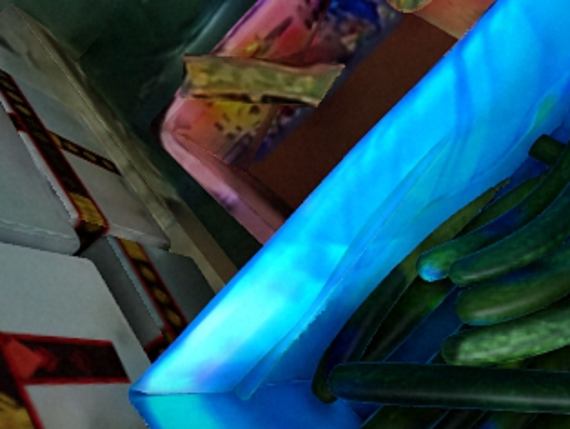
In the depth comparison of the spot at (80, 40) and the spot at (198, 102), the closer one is the spot at (198, 102).
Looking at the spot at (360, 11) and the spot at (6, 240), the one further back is the spot at (360, 11).
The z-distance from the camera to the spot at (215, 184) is sixty centimetres.
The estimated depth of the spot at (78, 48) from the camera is one hundred eighteen centimetres.
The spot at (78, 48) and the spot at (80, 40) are two centimetres apart.
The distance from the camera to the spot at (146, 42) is one hundred twelve centimetres.
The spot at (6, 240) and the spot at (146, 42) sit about seventy centimetres from each other.
